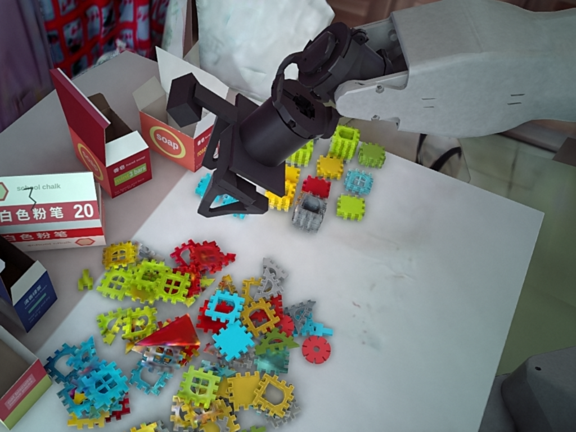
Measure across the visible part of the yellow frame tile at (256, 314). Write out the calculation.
True size ~ 5.2 cm
Edge pixels: (250, 303), (267, 331)
Size in the image = sqrt((267 - 250)**2 + (331 - 303)**2) = 33 px
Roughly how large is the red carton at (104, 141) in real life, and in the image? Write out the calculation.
True size ~ 22.3 cm
Edge pixels: (52, 81), (141, 183)
Size in the image = sqrt((141 - 52)**2 + (183 - 81)**2) = 135 px
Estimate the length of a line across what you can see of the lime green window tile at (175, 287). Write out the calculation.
True size ~ 5.2 cm
Edge pixels: (155, 283), (188, 290)
Size in the image = sqrt((188 - 155)**2 + (290 - 283)**2) = 34 px
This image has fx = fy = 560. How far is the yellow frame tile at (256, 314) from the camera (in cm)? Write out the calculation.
Distance from the camera = focal length * true size / size in the image = 560 * 5.2 / 33 = 88.2 cm
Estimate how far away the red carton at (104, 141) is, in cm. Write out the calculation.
Distance from the camera = focal length * true size / size in the image = 560 * 22.3 / 135 = 92.5 cm
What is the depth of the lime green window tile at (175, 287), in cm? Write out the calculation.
Distance from the camera = focal length * true size / size in the image = 560 * 5.2 / 34 = 85.6 cm
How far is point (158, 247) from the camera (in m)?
0.931
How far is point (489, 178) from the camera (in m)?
1.793
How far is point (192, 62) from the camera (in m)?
1.244
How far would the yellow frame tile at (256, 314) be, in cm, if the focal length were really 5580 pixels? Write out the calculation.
Distance from the camera = focal length * true size / size in the image = 5580 * 5.2 / 33 = 879.3 cm
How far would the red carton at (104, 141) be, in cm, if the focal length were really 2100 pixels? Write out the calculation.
Distance from the camera = focal length * true size / size in the image = 2100 * 22.3 / 135 = 346.9 cm
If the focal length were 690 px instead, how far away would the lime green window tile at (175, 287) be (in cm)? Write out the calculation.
Distance from the camera = focal length * true size / size in the image = 690 * 5.2 / 34 = 105.5 cm
